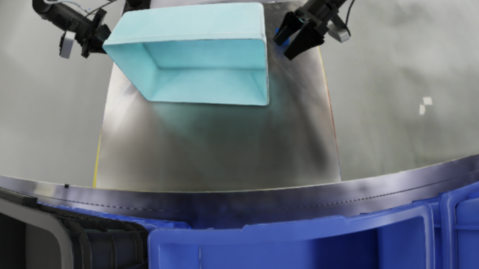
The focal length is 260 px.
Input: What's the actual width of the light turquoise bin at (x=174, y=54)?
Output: 0.358 m.
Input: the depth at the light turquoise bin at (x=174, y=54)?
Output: 0.644 m.
